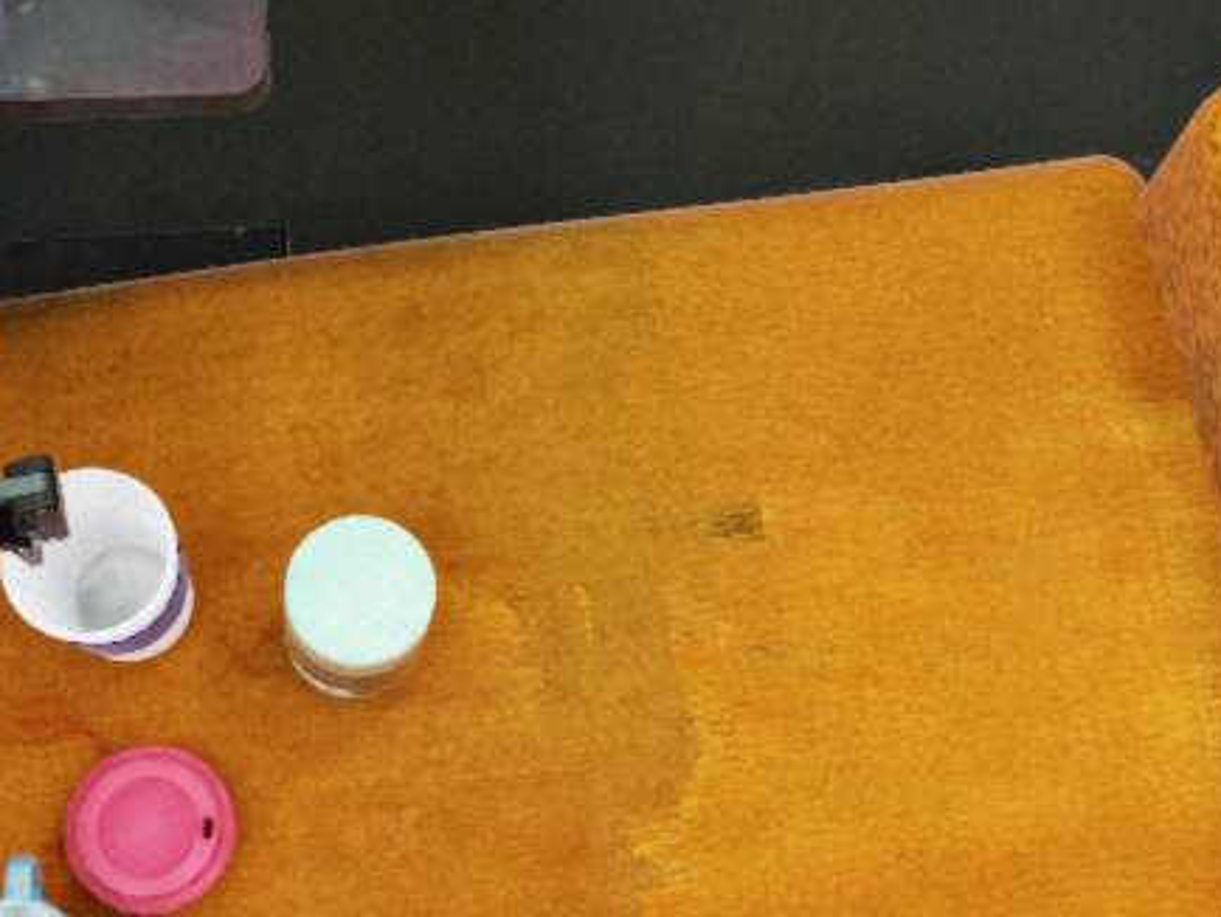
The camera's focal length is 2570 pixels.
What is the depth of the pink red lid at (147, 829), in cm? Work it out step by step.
Actual span ≈ 9.5 cm
Endpoints: (65, 829), (235, 829)
Span in the image = 235 - 65 = 170 px
Distance from the camera = focal length · actual span / span in the image = 2570 · 9.5 / 170 = 143.6 cm
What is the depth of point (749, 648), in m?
1.530
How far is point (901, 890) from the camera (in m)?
1.508
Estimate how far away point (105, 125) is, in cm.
208.2
